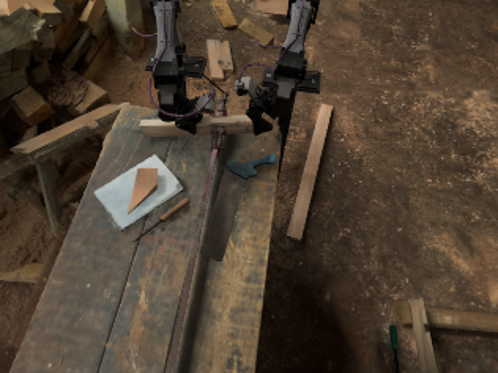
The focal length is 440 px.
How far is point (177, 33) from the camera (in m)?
1.540
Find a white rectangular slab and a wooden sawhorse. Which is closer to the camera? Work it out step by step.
White rectangular slab: at (117, 194), depth ≈ 140.5 cm
Wooden sawhorse: at (49, 192), depth ≈ 176.2 cm
Comparison: 140.5 < 176.2
Answer: white rectangular slab
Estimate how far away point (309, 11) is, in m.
1.292
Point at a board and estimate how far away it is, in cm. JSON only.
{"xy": [427, 367], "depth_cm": 182.2}
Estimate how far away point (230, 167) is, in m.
1.475
